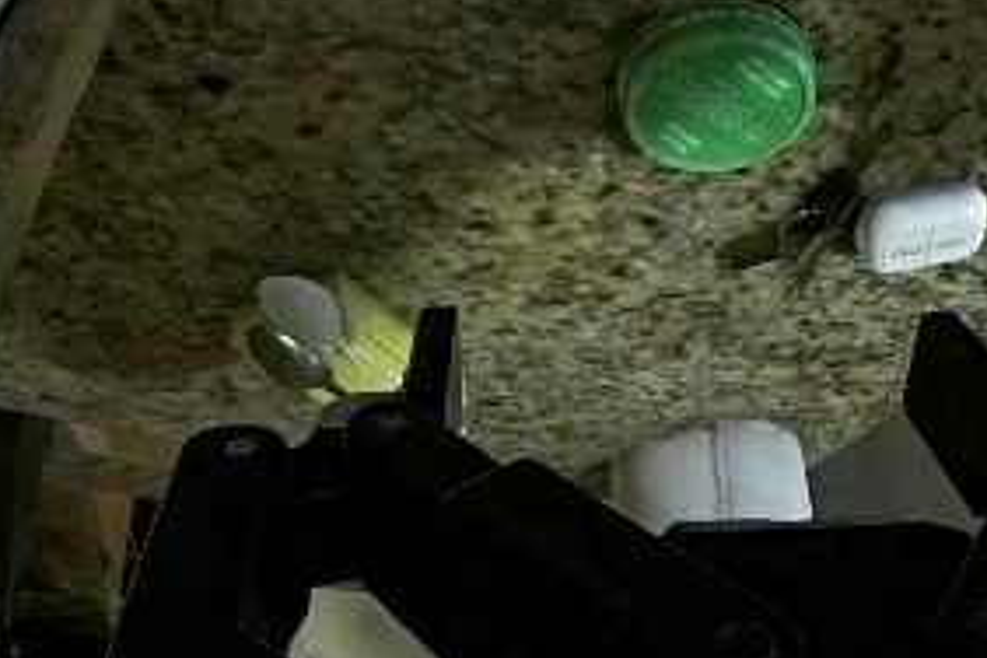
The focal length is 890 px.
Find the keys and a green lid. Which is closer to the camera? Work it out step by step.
Keys: at (838, 187), depth ~ 34.6 cm
Green lid: at (736, 75), depth ~ 28.7 cm
Compare the depths: 28.7 < 34.6
Answer: green lid
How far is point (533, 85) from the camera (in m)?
0.312
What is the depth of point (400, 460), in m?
0.105
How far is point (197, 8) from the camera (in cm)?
27.5
